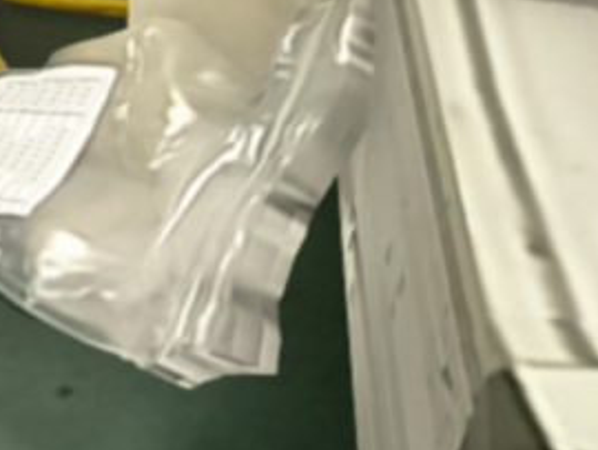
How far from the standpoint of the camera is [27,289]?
36.2 centimetres

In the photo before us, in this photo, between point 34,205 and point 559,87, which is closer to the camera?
point 559,87

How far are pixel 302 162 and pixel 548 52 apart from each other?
0.084 metres

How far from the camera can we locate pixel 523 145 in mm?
282

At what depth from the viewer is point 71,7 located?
551 mm

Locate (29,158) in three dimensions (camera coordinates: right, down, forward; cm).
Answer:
(-9.9, -2.5, 40.2)

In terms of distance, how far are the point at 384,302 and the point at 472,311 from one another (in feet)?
0.299

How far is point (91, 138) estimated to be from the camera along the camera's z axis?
0.405 m

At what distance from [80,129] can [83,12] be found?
16.9cm

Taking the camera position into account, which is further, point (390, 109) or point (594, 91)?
point (390, 109)

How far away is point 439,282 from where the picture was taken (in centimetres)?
27.5

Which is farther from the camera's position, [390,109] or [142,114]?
[142,114]

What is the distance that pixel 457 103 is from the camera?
0.291 meters

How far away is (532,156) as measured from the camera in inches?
10.98

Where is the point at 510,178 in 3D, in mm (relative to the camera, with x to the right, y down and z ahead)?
(49, -11, 271)

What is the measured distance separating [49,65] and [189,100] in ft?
0.232

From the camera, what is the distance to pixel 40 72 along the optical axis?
45.1 centimetres
